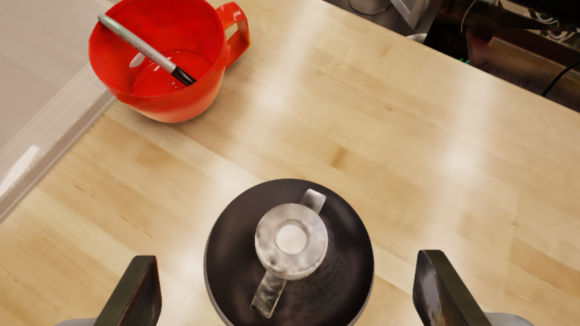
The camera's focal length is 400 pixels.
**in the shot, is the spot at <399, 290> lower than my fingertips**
Yes.

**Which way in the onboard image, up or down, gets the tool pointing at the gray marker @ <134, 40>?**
Up.

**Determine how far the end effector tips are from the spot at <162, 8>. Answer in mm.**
387 millimeters.

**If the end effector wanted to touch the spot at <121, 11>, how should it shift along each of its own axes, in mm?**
Left: 169 millimeters, up: 83 millimeters and forward: 332 millimeters.

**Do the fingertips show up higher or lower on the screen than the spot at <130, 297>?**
Higher.

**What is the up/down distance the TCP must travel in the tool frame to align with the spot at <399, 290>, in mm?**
Down: 164 millimeters.

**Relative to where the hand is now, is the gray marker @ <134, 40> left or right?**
Left.

